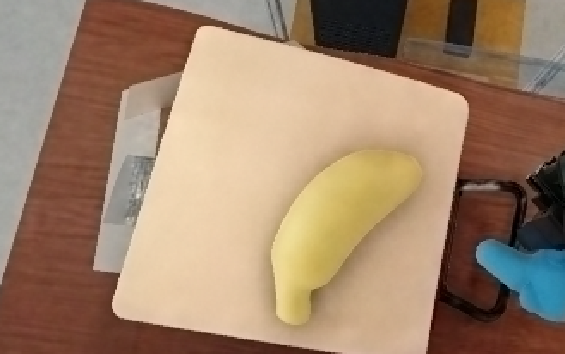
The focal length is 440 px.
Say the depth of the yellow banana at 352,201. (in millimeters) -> 203
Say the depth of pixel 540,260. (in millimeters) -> 170
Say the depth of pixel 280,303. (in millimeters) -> 209
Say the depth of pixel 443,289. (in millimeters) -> 267
